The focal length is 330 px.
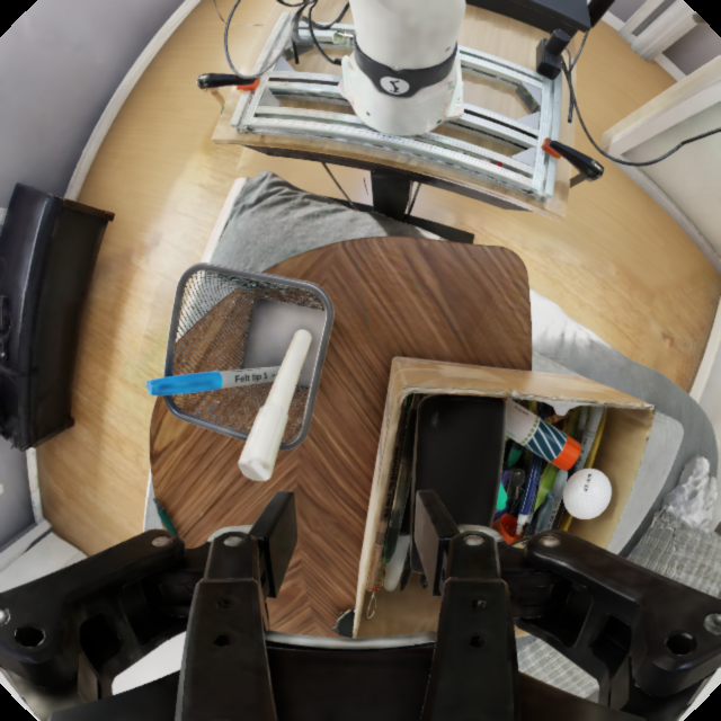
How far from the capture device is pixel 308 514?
1.021 feet

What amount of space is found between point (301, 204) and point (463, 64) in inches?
19.73

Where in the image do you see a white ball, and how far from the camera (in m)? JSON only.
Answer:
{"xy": [590, 500], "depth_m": 0.195}

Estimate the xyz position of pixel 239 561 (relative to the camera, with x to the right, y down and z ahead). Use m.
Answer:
(-0.027, 0.044, 0.061)

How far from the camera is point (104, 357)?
1.318m

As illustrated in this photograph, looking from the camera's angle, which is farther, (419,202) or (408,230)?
(419,202)

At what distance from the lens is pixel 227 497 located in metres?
0.313

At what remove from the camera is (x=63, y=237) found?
934mm

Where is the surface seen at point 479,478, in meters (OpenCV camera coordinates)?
(0.080, 0.079, 0.204)

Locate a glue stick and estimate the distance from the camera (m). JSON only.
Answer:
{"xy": [560, 455], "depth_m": 0.213}

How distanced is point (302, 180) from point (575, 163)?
104.0 cm

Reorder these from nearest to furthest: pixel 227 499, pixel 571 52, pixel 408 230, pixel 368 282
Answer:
1. pixel 368 282
2. pixel 227 499
3. pixel 571 52
4. pixel 408 230

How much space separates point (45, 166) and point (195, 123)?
809mm

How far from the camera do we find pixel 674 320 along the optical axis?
1.150 meters

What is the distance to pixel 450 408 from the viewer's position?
20.2 centimetres

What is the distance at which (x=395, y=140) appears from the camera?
1.318 feet

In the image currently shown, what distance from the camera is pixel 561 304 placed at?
118.2cm

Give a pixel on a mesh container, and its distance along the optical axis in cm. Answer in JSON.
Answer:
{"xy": [265, 316], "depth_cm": 28.3}

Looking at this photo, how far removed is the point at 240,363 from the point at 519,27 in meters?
0.779

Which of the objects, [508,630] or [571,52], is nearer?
[508,630]
